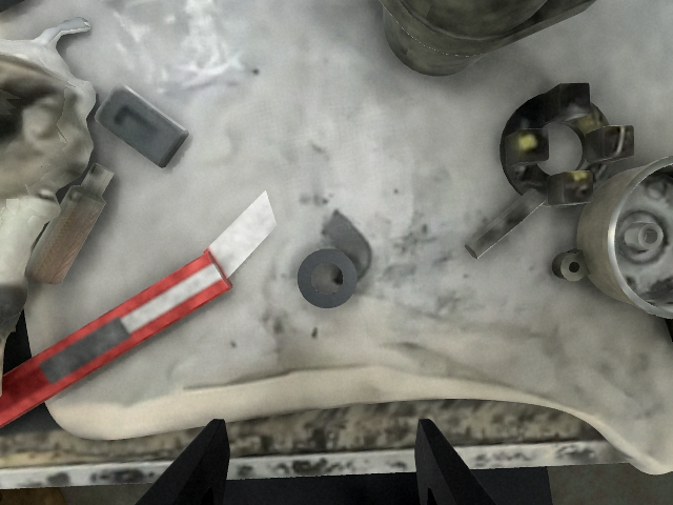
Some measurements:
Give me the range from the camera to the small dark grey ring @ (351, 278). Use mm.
176
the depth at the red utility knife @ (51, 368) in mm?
181
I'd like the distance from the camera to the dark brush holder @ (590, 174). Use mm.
178
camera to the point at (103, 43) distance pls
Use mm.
186
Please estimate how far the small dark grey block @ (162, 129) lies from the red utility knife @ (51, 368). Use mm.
117
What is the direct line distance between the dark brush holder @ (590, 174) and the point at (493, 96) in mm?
56
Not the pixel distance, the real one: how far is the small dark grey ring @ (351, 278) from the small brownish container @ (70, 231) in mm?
124
